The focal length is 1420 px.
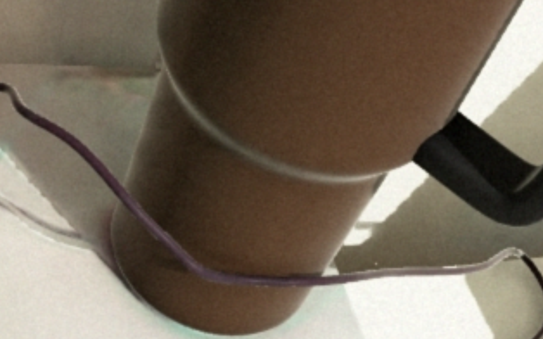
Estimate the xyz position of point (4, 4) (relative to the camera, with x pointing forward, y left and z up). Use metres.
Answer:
(0.531, 0.099, 0.061)

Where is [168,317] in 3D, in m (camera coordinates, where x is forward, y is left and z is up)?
(0.498, 0.036, -0.052)

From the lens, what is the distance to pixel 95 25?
1.818 feet

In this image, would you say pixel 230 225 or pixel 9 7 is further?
pixel 9 7

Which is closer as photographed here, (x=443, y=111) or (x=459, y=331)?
(x=443, y=111)

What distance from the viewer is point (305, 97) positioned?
1.317 ft

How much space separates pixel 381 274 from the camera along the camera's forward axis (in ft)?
1.723

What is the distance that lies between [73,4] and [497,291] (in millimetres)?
264

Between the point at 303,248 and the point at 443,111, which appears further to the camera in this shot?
the point at 303,248

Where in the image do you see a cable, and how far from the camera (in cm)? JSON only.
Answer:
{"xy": [533, 268], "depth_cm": 69.3}

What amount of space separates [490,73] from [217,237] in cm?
24.0

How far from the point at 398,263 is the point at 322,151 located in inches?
14.25

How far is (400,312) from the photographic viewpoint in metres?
0.653

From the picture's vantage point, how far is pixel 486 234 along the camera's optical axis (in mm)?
774

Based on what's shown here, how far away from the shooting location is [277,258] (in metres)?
0.467

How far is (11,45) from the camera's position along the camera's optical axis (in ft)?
1.800

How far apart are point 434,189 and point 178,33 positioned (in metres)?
0.325

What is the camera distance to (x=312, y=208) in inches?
17.67
